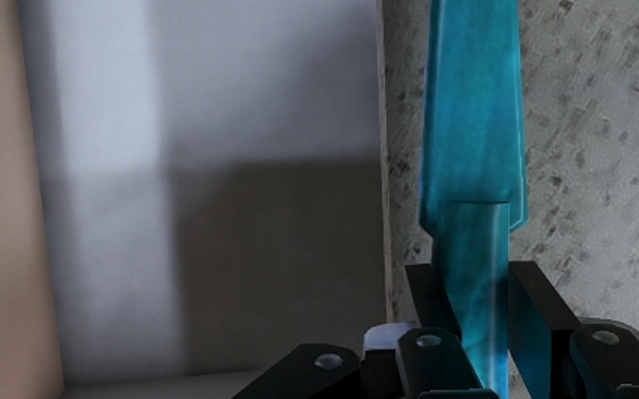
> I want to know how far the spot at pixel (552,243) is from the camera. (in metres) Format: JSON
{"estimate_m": 0.221}
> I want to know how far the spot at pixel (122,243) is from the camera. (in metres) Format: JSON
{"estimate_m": 0.340}
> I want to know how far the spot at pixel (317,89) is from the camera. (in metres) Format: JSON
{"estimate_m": 0.333}
